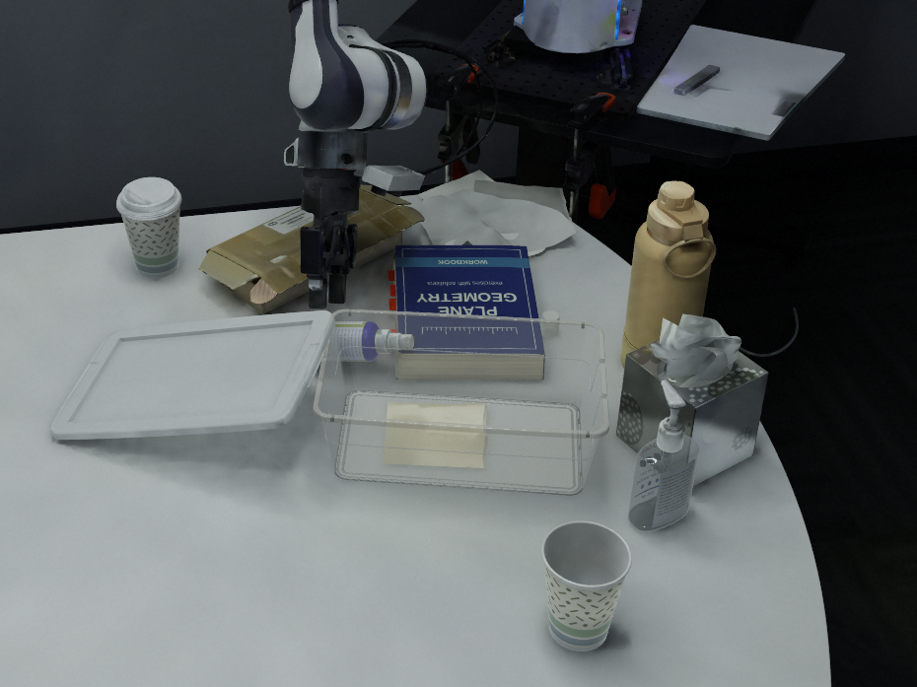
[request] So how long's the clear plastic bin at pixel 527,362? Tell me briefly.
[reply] Somewhere around 0.33 metres.
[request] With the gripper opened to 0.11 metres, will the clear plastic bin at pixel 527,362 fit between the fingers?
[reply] no
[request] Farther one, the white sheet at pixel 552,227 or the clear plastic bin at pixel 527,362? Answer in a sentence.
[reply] It's the white sheet.
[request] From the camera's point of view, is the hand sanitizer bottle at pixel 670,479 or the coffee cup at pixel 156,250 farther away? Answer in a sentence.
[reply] The coffee cup is the farther one.
